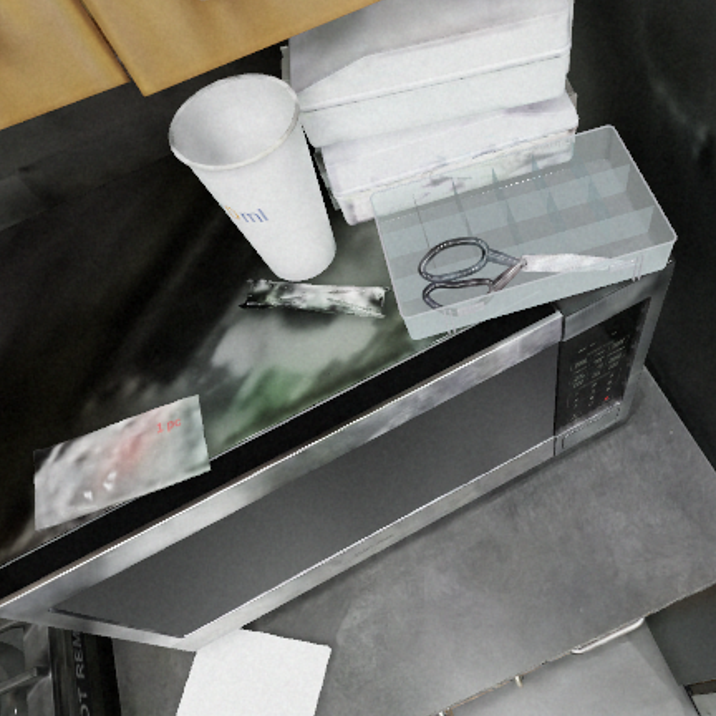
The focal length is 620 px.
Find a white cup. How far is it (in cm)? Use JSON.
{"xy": [264, 194], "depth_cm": 41.1}
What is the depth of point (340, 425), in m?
0.44
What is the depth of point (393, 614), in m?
0.68
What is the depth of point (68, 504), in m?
0.43
